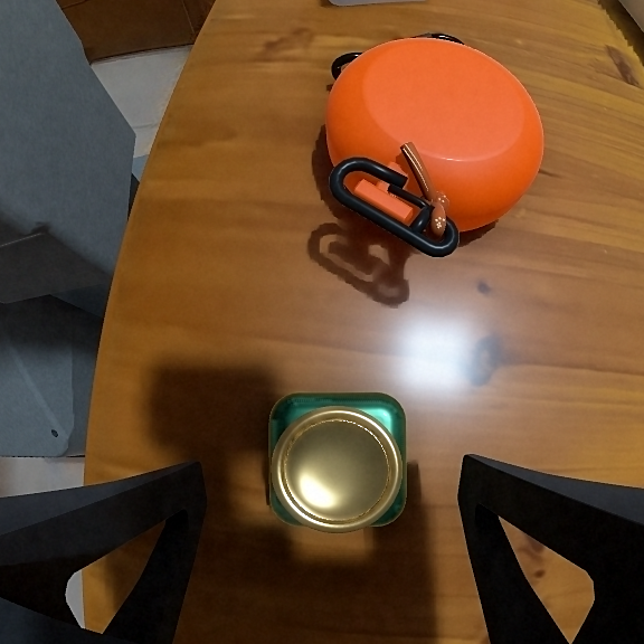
<question>The surface at x=380, y=185 and the orange round case near x=437, y=117, which one is more close to the robot fingers?</question>
<answer>The fingertips lie closer to one of the surface at x=380, y=185 and the orange round case near x=437, y=117: the surface at x=380, y=185.</answer>
<question>What's the sideways correction so the jaws line up with the surface at x=376, y=305 (cm)?</question>
<answer>The left-right offset of the surface at x=376, y=305 with respect to the end effector is 1.5 cm right.</answer>
<question>How much more must the gripper move forward for its fingers to be level with the surface at x=376, y=305 (cm)?</question>
<answer>Measured along the approach axis, the fingertips are short of the surface at x=376, y=305 by 5.3 cm.</answer>
<question>I want to point straight at the surface at x=376, y=305. In my camera view, up or down?</question>
<answer>In the camera picture, the jaws need to travel toward the surface at x=376, y=305 by going up.</answer>
